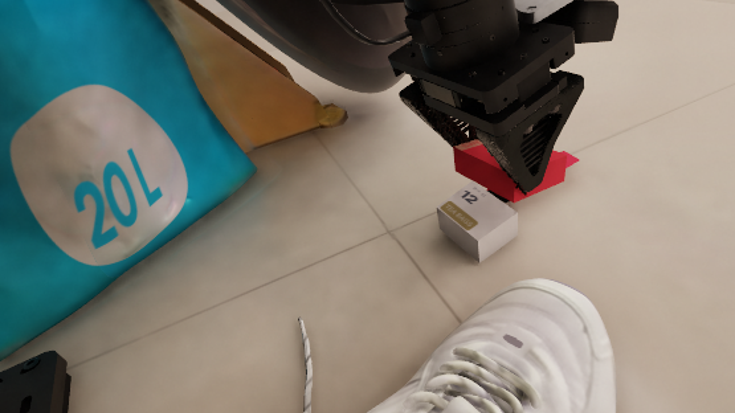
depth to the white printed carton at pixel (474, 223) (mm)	336
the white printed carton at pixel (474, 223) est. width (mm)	62
